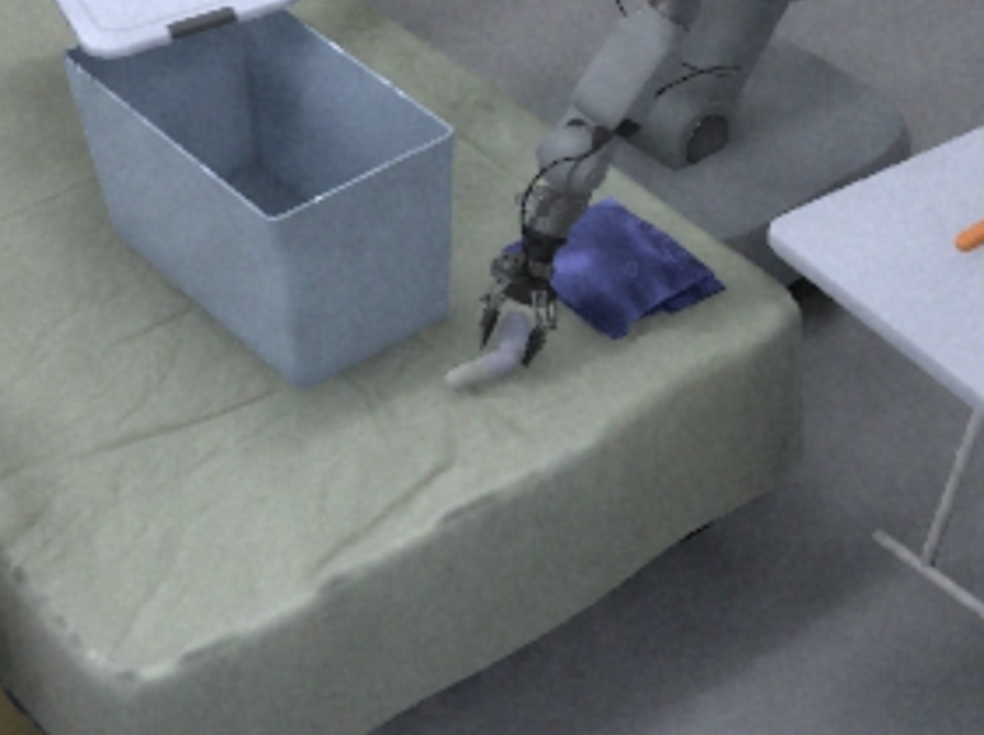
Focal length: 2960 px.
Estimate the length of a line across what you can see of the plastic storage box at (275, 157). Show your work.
Physical span ≈ 44.4 cm
Edge pixels: (171, 279), (357, 63)
Apparent span = √((357 − 171)² + (279 − 63)²) = 285 px
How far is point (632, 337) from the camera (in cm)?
432.3
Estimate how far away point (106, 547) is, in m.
4.05
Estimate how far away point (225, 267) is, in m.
4.30
